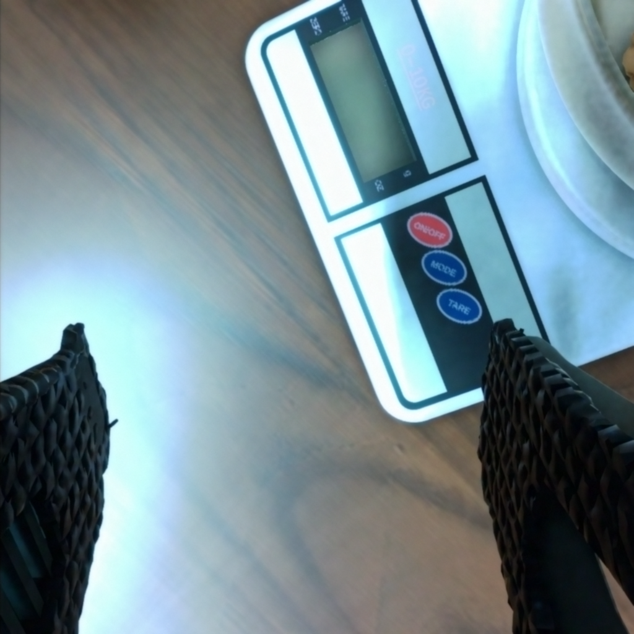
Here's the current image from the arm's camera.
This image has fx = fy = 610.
please estimate depth for the spot at [249, 151]
[centimeters] Number only.
Answer: 23.1
I need the actual distance from the spot at [249, 151] to the spot at [369, 548], not the on-screen one. [centimeters] Number only.
Answer: 15.9
As seen in the photo, which lies farther from the camera: the spot at [75, 413] or the spot at [552, 305]?
Answer: spot at [552, 305]
Distance of the spot at [557, 236] from the lens, in centimeters? Number only.
Answer: 20.8
From where this photo was taken, how far away is the spot at [369, 548], in centimeters? Number only.
Answer: 23.8
